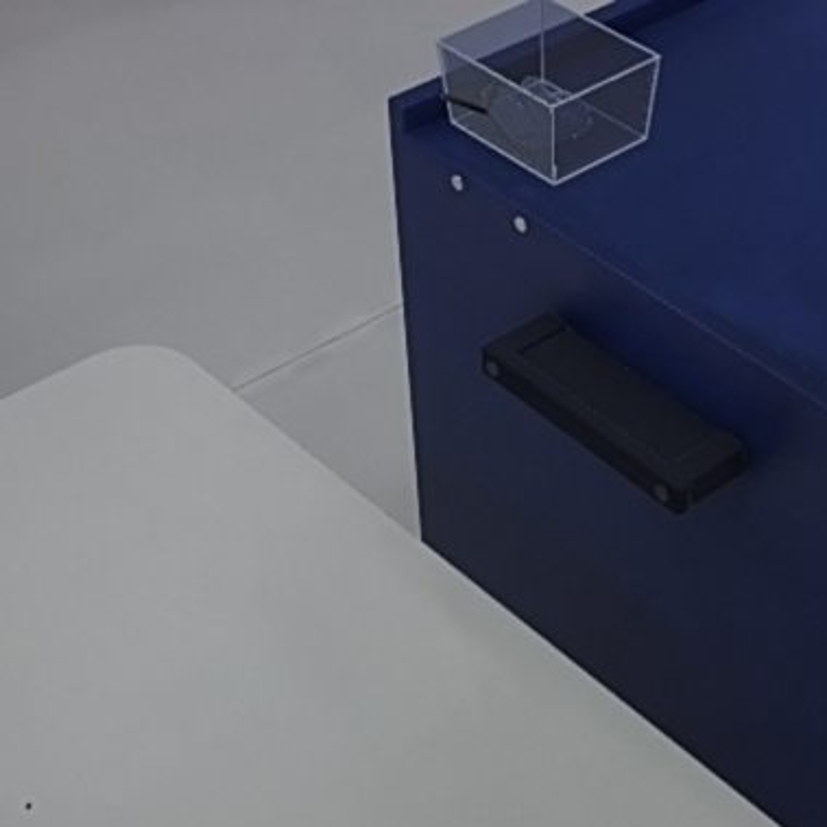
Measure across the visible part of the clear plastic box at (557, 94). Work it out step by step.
Actual span ≈ 11.1 cm
Endpoints: (444, 35), (643, 139)
Apparent span = √((643 − 444)² + (139 − 35)²) = 225 px
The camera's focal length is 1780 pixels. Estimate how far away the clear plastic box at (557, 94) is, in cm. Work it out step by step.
Depth = focal length × actual span / apparent span = 1780 × 11.1 / 225 = 87.8 cm
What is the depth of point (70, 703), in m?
0.813
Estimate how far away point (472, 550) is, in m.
1.053
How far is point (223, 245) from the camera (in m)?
2.308
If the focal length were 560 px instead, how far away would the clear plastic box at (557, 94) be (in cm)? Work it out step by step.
Depth = focal length × actual span / apparent span = 560 × 11.1 / 225 = 27.6 cm
